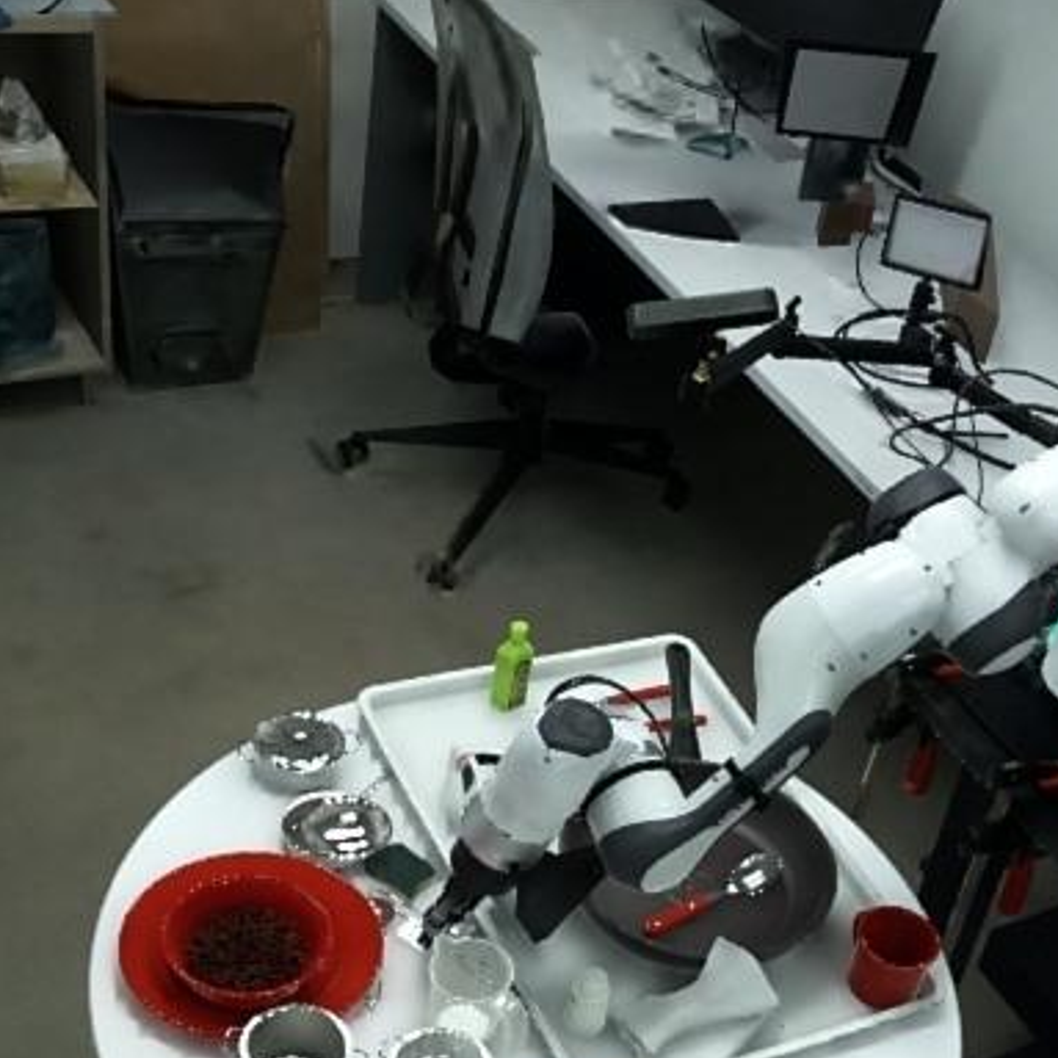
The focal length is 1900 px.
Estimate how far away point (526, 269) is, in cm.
336.5
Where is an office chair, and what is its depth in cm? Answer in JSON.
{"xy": [495, 109], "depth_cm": 324.0}
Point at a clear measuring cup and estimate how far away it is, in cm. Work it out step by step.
Position in the image: (457, 979)
Endpoints: (430, 998), (516, 998)
Size in the image = 516 - 430 = 86 px
Real size ≈ 8.3 cm
Depth = focal length × real size / size in the image = 1900 × 8.3 / 86 = 183.4 cm
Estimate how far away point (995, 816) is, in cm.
211.7
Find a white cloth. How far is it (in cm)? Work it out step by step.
Position in the image: (733, 987)
Endpoints: (680, 989), (730, 1057)
Size in the image = √((730 - 680)² + (1057 - 989)²) = 84 px
Real size ≈ 8.7 cm
Depth = focal length × real size / size in the image = 1900 × 8.7 / 84 = 196.8 cm
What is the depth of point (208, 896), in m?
1.917
